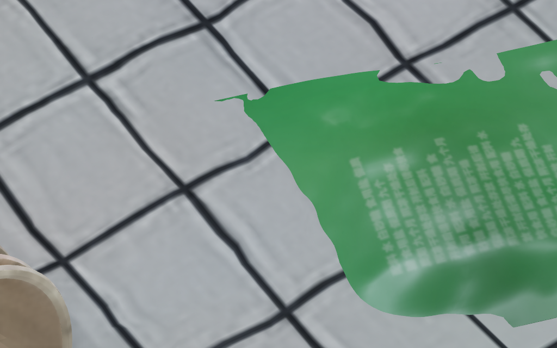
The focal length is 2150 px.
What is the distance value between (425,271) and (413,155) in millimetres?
36

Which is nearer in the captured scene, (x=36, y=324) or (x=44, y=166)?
(x=36, y=324)

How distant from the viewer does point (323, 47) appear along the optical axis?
605 mm

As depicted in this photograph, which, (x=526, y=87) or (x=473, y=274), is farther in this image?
(x=526, y=87)

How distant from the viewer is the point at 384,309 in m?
0.553

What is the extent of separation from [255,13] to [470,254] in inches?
4.03

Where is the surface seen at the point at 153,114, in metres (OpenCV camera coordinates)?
(-0.034, -0.016, 0.591)

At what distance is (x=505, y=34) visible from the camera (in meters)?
0.607

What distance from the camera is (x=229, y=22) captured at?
2.005 feet

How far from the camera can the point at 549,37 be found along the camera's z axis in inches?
23.88

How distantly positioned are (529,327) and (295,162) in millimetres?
79

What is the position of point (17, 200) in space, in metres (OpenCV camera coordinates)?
(-0.070, 0.007, 0.574)

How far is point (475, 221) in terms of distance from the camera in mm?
566

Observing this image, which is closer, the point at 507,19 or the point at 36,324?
the point at 36,324

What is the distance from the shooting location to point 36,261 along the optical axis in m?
0.563

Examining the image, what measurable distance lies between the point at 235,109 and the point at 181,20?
0.036 m

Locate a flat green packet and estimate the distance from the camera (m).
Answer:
[487, 232], 0.563 m

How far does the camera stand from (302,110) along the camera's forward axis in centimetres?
59.1
